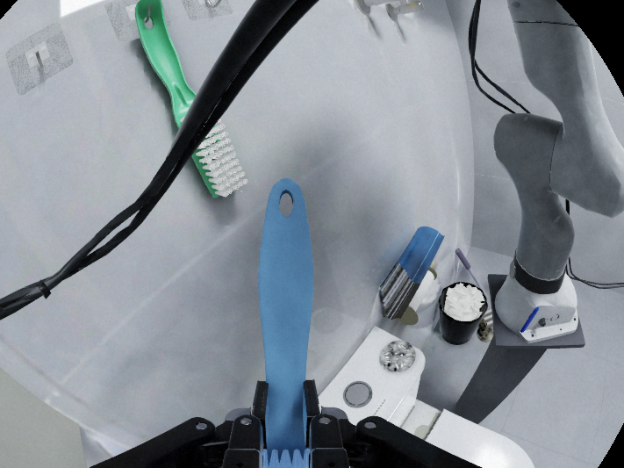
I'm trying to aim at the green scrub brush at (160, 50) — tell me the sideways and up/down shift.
Shift 4.9 inches left and 11.1 inches up.
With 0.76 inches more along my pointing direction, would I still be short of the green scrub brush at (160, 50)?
yes
